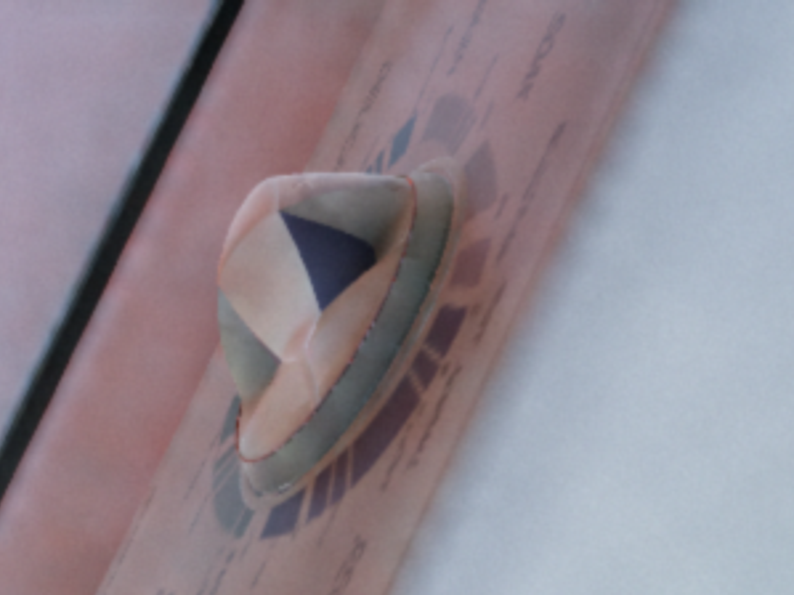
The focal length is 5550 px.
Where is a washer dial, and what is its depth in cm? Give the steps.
Pixel: (293, 264)
Endpoints: (236, 446), (371, 175)
Size in the image = sqrt((371 - 236)**2 + (446 - 175)**2) = 303 px
Actual size ~ 5.6 cm
Distance = focal length * actual size / size in the image = 5550 * 5.6 / 303 = 102.6 cm
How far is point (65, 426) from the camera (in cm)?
109.1
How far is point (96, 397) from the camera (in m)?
1.092
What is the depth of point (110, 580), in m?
1.064
